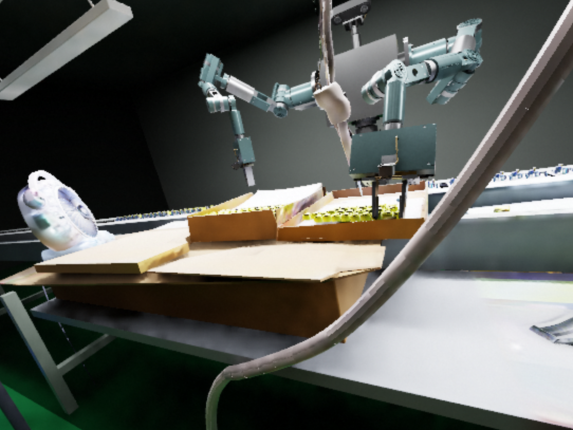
- The brown cardboard tray at pixel (205, 231): more than 87 cm from the lens or not?
(A) No (B) Yes
- A
- i need the depth for the circuit board panel at pixel (514, 175)
(A) 32.4 cm (B) 63.0 cm (C) 16.6 cm (D) 8.5 cm
- B
- Work out how far the white desk fan at pixel (50, 208) is from the camera's viewpoint.
(A) 73.8 cm (B) 50.7 cm
- A
- I'd like to know how much farther the point at (153, 392) is than the flat brown cardboard at pixel (160, 261) from where the camera is.
(A) 156.0 cm (B) 46.2 cm (C) 69.3 cm (D) 104.0 cm
- C
